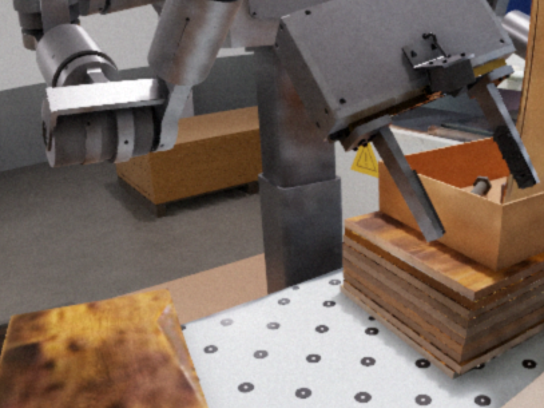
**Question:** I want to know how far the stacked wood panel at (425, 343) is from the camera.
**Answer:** Approximately 0.61 m.

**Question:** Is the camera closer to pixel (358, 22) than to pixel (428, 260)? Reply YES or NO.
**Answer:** YES.

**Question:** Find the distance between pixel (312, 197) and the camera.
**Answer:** Approximately 1.10 m.

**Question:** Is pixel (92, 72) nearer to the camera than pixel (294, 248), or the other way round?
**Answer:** Pixel (92, 72).

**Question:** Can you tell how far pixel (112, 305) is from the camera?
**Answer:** Approximately 0.78 m.

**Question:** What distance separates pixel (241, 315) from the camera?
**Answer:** Approximately 0.76 m.

